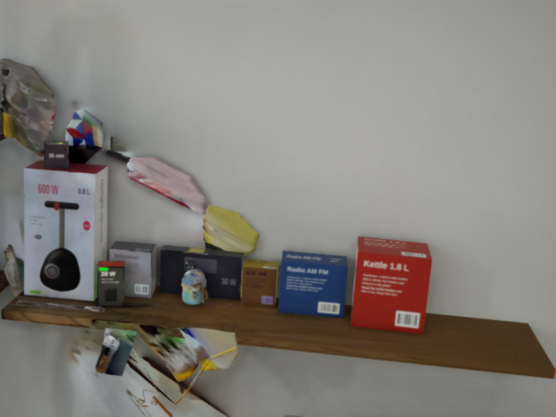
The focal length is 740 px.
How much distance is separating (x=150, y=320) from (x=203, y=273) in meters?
0.202

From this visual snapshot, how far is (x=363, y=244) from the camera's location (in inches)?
77.16

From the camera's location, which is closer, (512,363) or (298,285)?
(512,363)

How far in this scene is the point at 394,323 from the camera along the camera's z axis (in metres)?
1.940

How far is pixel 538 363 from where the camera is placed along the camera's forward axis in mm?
1827

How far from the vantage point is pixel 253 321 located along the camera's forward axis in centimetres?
193.8

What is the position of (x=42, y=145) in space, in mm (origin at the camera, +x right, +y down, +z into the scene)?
(-644, -173, 2009)

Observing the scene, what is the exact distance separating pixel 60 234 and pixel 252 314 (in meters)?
0.552

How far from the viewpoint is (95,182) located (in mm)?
1920

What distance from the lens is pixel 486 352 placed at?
1868 millimetres

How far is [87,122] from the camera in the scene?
2.015 m

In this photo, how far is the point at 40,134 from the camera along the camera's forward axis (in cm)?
199.8

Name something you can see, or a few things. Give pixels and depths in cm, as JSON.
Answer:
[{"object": "pink packet", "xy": [163, 183], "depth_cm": 202.9}, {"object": "black puzzle cube box", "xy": [53, 154], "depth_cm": 193.8}, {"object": "red kettle box", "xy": [384, 279], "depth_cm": 191.0}, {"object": "white appliance box", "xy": [71, 202], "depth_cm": 193.1}, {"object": "blue radio box", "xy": [321, 292], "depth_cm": 198.2}]

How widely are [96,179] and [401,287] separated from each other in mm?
843

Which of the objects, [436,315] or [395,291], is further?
[436,315]

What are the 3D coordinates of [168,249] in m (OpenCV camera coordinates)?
(-0.305, 0.114, 2.043)

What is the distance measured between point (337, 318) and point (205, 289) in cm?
37.7

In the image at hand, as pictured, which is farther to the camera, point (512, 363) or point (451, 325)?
point (451, 325)
